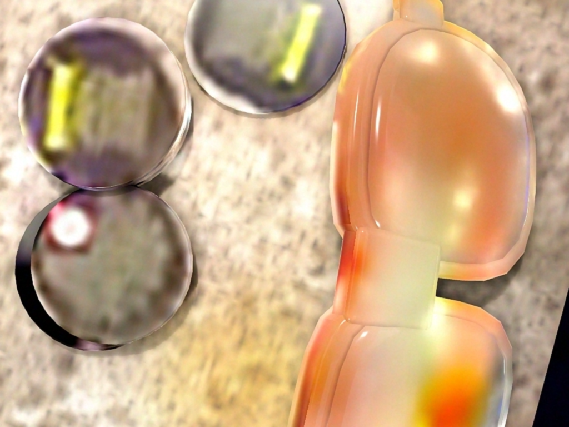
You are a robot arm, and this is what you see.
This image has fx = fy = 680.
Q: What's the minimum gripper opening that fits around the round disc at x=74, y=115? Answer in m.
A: ~0.040 meters
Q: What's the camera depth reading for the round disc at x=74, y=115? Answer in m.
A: ~0.161 meters
